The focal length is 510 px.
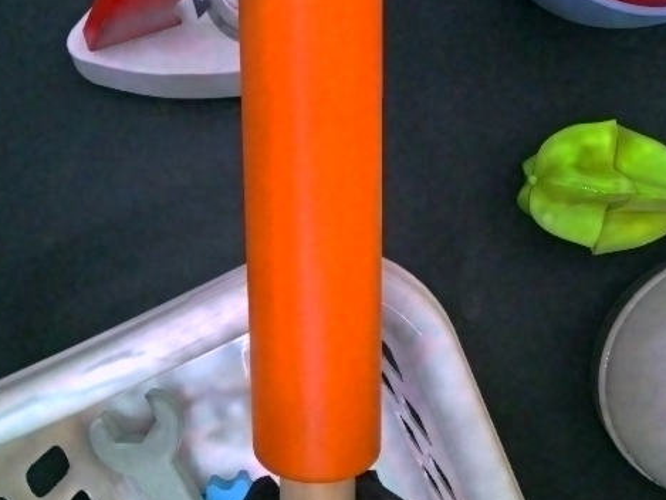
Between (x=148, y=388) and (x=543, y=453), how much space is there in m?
0.205

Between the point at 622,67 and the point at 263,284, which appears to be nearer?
the point at 263,284

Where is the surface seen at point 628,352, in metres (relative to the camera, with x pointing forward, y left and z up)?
(0.237, -0.131, -0.046)

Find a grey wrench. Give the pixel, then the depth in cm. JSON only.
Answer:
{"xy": [137, 455], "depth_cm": 23.5}

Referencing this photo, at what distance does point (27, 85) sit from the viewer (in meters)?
0.232

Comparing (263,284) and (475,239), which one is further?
(475,239)

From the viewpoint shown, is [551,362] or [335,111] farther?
[551,362]

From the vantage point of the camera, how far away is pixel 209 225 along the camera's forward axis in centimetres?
24.6

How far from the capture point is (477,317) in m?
0.259

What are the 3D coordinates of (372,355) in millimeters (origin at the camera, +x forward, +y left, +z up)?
(71, -5, -15)

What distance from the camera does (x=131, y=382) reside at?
0.137 m

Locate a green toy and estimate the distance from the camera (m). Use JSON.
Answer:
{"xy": [575, 193], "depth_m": 0.209}

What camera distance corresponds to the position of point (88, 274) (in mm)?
245

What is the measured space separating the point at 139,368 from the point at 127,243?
0.125 metres

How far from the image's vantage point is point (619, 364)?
9.46 inches

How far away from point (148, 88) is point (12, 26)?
7.5cm

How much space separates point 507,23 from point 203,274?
0.615 feet

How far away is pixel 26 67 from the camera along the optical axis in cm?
23.1

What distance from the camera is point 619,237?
0.754 ft
